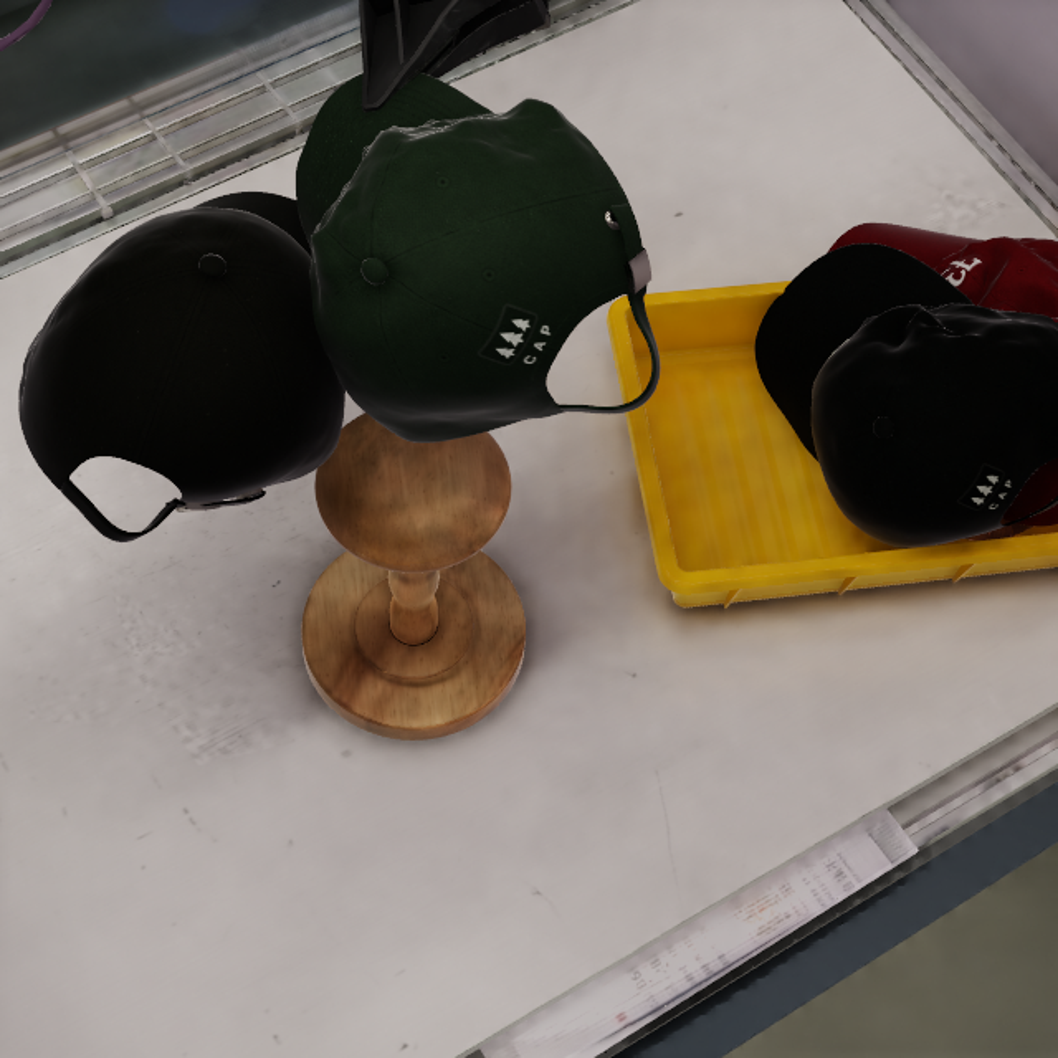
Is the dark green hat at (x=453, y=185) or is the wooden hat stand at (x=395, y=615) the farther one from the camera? My answer is the wooden hat stand.
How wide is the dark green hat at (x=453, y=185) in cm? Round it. roughly 18 centimetres
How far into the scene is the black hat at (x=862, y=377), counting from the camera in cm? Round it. That's 146 centimetres.
